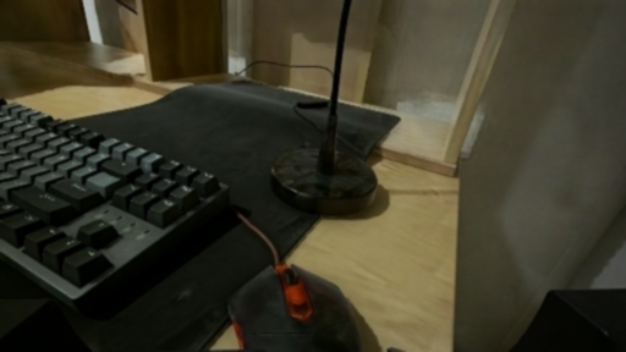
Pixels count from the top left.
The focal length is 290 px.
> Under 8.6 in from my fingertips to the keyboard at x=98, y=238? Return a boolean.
true
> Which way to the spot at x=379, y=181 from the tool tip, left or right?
Easy: right.
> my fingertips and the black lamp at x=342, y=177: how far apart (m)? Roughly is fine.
About 0.20 m from the black lamp at x=342, y=177.
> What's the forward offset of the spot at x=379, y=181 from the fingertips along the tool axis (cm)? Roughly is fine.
Roughly 25 cm ahead of the tips.
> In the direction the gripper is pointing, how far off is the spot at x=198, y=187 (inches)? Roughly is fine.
Roughly 5 in ahead of the tips.
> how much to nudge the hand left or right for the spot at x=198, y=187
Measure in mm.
Should be 93 mm to the left.
